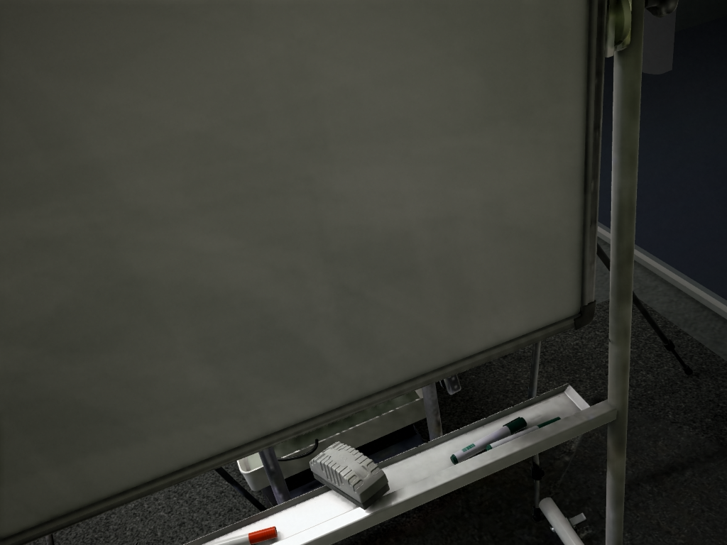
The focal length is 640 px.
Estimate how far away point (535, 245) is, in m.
0.846
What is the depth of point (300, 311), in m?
0.770
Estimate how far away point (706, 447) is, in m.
1.749
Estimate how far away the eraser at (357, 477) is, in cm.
105.3
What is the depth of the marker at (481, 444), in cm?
109.6
